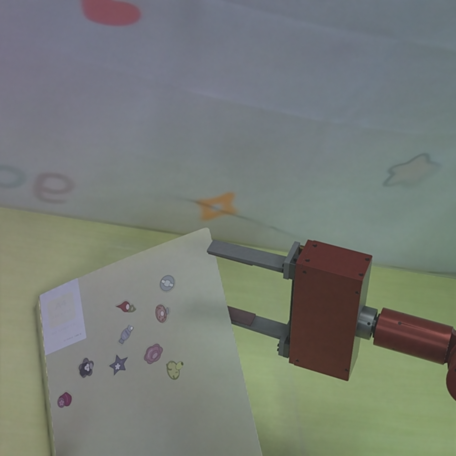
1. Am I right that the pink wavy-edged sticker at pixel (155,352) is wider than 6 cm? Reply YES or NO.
NO.
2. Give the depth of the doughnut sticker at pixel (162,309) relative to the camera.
110.0 cm.
